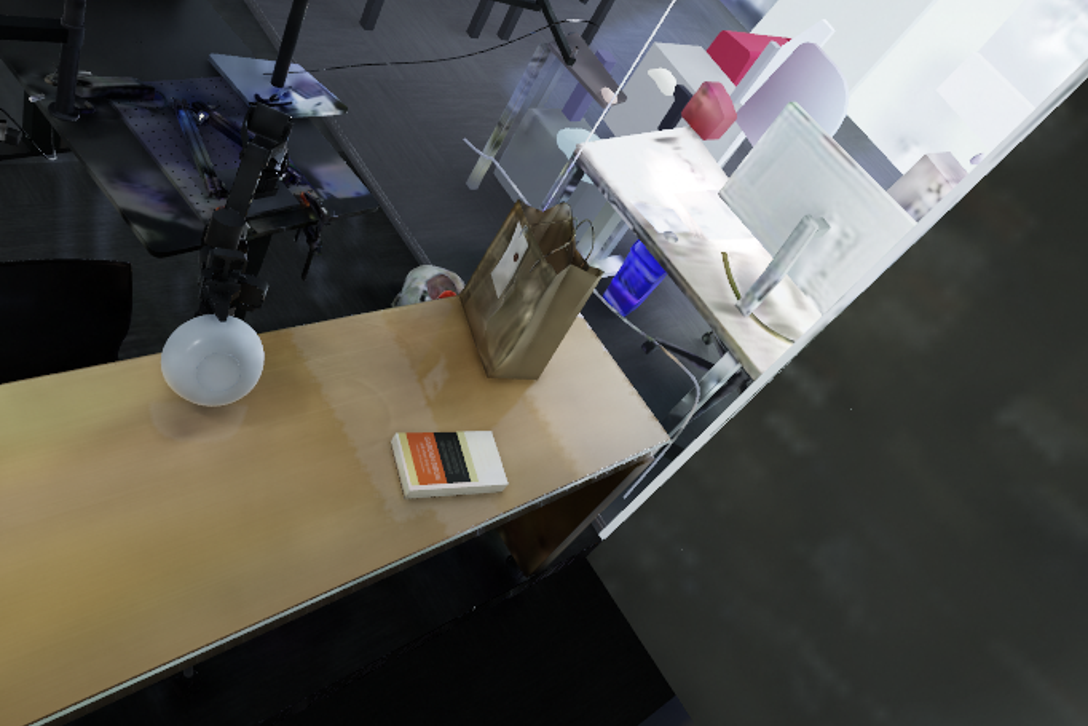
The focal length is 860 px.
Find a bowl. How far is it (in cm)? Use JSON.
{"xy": [217, 359], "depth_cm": 147.1}
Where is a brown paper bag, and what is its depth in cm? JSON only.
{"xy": [512, 278], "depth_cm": 188.3}
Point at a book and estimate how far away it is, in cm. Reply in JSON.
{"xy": [445, 469], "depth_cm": 168.8}
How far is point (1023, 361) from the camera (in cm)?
174.9
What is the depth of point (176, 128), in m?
2.006
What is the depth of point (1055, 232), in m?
1.658
